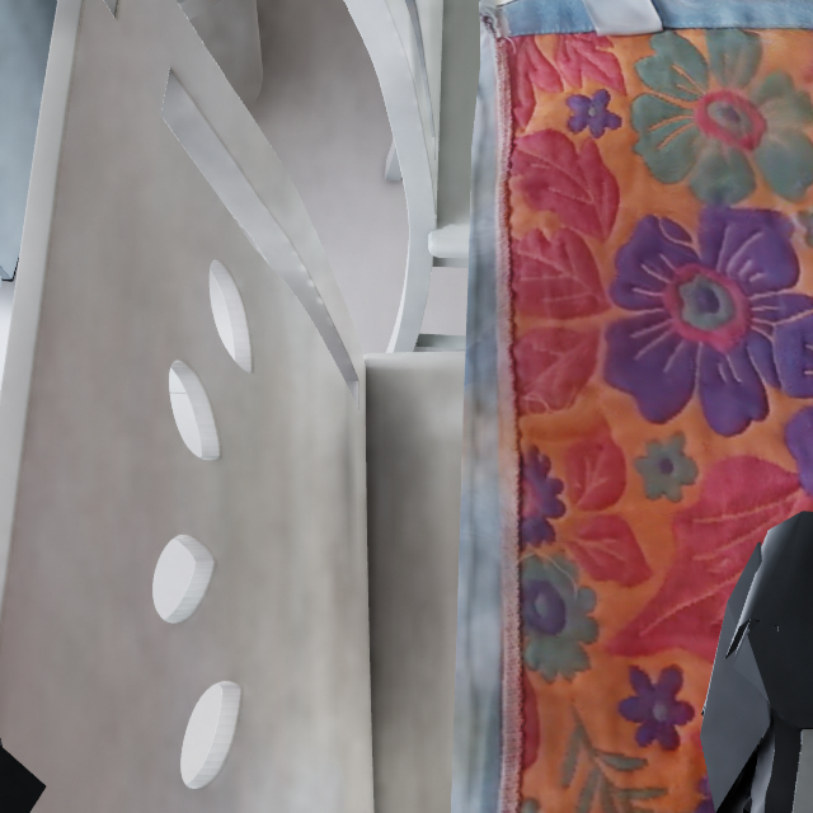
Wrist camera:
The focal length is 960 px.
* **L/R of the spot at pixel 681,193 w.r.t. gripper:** Right
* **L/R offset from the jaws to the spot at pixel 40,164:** 4.2 in left
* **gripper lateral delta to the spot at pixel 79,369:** 3.8 in left
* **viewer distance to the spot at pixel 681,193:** 18.8 in
